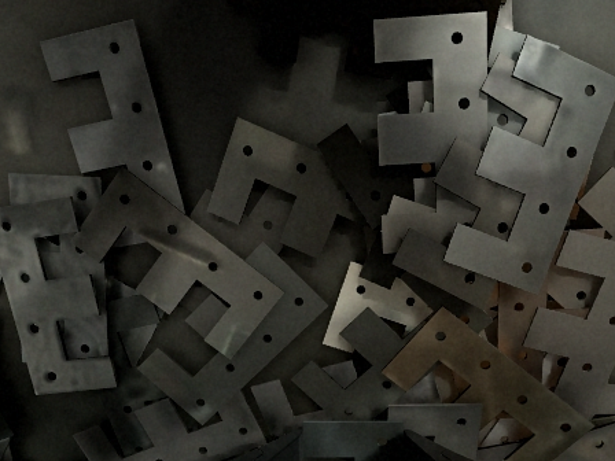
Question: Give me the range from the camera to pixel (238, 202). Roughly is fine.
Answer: About 7in

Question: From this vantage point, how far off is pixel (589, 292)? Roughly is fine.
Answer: About 6in

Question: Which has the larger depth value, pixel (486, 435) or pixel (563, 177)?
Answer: Pixel (486, 435)

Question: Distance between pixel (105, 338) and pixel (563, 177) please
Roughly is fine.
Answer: About 10in

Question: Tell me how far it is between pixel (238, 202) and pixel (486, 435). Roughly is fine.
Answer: About 7in

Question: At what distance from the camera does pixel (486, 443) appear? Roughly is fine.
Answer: About 6in

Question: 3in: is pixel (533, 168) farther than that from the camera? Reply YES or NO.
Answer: YES

